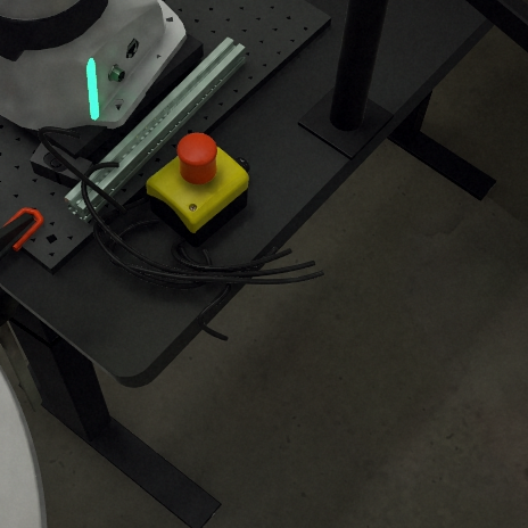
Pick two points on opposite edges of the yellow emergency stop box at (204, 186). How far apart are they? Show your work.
Physical span ~ 10.6 cm
Endpoints: (163, 221), (239, 157)
Span in pixels = sqrt((239 - 163)**2 + (221 - 157)**2) = 99 px
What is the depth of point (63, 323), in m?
0.82
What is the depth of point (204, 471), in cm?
158.3
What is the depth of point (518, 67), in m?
2.11
